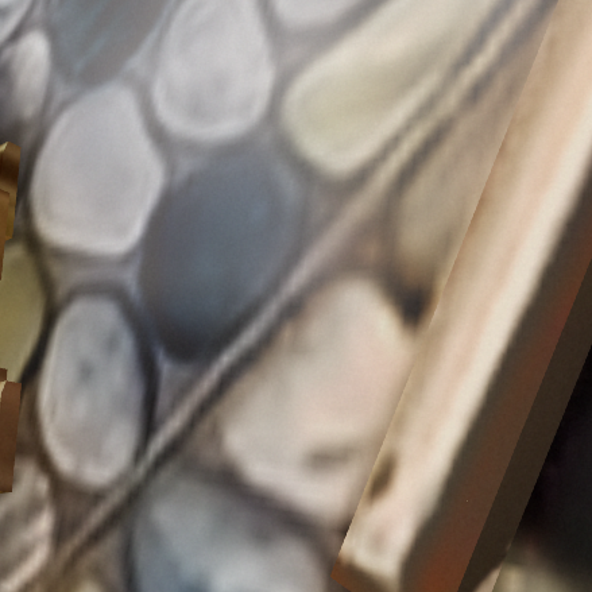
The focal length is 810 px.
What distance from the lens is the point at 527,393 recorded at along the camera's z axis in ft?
0.329

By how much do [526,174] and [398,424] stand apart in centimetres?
3.7

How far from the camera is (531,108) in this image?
4.36 inches

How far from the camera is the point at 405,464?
4.22 inches

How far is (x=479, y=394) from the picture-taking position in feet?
0.339

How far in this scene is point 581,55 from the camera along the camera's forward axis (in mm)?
108

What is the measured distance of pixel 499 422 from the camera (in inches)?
3.98

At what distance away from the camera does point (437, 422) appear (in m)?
0.106

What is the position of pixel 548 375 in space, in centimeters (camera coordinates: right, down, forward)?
(3.1, 1.0, 10.1)

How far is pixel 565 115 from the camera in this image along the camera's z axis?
0.107m

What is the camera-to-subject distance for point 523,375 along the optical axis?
0.332ft

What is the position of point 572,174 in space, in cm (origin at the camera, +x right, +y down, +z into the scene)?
(3.5, -1.5, 10.4)

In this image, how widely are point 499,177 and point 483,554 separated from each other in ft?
0.163

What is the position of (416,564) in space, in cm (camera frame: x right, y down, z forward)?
(1.5, 3.5, 10.2)
